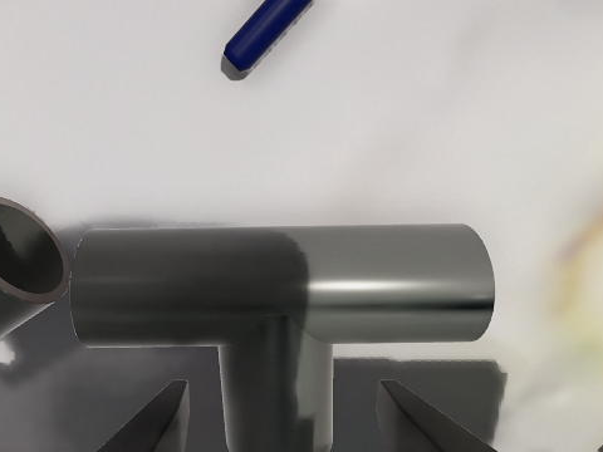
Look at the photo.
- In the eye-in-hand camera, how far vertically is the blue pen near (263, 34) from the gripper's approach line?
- Move 0.090 m up.
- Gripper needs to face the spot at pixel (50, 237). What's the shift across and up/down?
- I'd say 0.064 m to the left and 0.040 m up.
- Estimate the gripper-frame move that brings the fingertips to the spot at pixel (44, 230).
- The fingertips need to go 0.065 m to the left, 0.042 m up and 0.015 m forward.
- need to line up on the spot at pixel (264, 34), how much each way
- About 0.005 m to the left and 0.090 m up.
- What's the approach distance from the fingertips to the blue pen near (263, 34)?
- 0.008 m from the fingertips.
